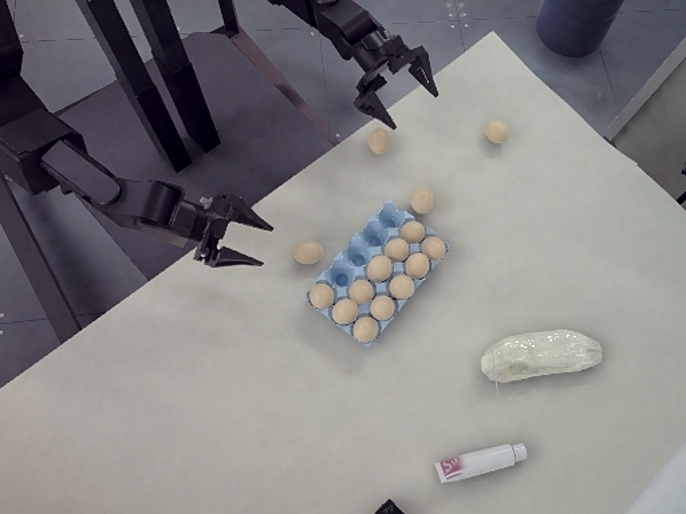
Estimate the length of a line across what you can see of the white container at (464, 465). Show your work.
Physical size ≈ 12.5 cm
Edge pixels: (438, 472), (514, 453)
Size in the image = √((514 − 438)² + (472 − 453)²) = 78 px
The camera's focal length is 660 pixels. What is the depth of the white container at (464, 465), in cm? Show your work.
Depth = focal length × physical size / size in the image = 660 × 12.5 / 78 = 105.8 cm
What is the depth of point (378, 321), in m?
1.109
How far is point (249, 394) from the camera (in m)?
1.077
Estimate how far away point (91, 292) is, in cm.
187.9
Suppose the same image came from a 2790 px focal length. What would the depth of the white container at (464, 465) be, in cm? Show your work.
Depth = focal length × physical size / size in the image = 2790 × 12.5 / 78 = 447.1 cm
